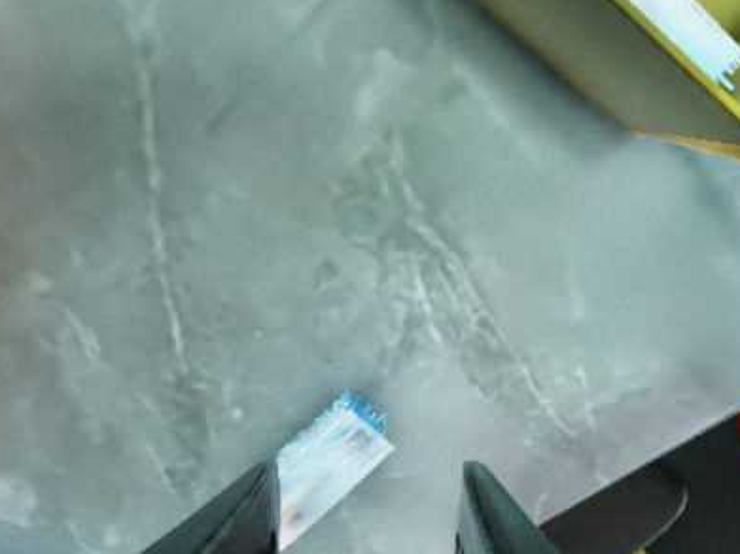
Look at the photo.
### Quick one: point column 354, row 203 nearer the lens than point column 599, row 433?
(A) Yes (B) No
A

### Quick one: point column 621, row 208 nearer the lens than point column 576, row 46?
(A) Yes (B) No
B

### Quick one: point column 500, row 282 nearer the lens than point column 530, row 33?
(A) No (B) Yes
A

